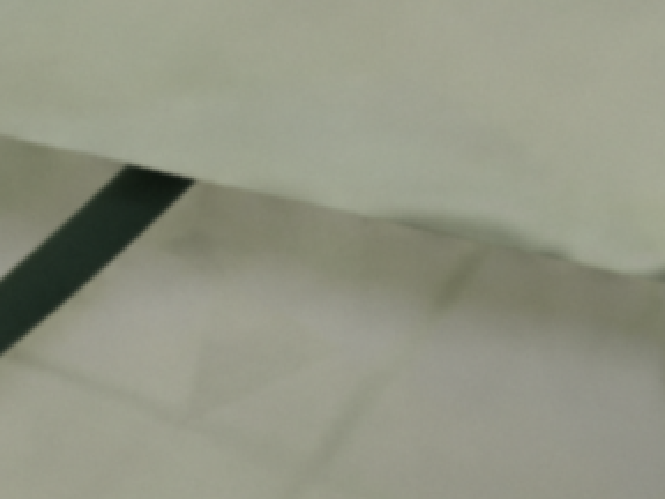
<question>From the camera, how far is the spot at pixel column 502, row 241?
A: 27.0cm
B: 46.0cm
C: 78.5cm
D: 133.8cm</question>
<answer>B</answer>
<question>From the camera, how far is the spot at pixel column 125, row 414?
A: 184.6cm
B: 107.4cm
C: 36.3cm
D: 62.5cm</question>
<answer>D</answer>
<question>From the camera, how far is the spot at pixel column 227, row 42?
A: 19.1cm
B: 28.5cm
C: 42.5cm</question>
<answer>C</answer>
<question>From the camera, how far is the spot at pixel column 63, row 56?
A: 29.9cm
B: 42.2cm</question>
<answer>B</answer>
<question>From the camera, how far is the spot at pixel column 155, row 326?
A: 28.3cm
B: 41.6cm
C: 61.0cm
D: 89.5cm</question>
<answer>C</answer>
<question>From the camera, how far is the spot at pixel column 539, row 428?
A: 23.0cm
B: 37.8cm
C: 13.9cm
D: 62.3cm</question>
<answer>D</answer>
